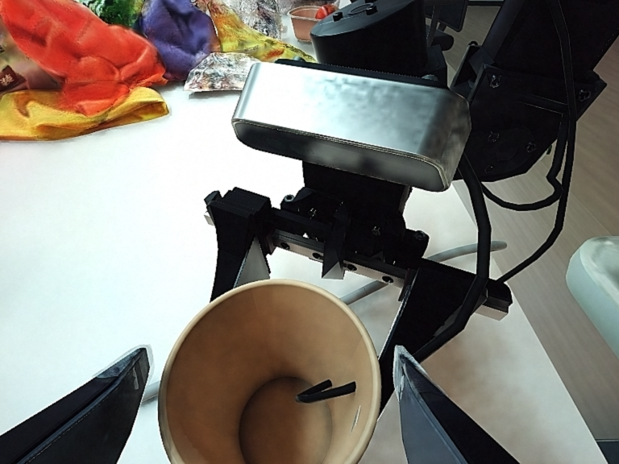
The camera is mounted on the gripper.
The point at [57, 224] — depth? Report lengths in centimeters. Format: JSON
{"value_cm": 29.4}

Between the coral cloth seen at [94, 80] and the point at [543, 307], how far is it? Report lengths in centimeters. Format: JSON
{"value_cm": 139.9}

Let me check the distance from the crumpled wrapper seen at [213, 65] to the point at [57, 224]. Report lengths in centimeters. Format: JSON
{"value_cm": 33.1}

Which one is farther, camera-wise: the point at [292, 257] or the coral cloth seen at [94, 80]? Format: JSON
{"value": "coral cloth seen at [94, 80]"}

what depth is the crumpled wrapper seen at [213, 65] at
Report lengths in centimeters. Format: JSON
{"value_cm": 47.9}

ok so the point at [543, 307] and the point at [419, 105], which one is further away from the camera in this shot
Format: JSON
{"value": "point at [543, 307]"}

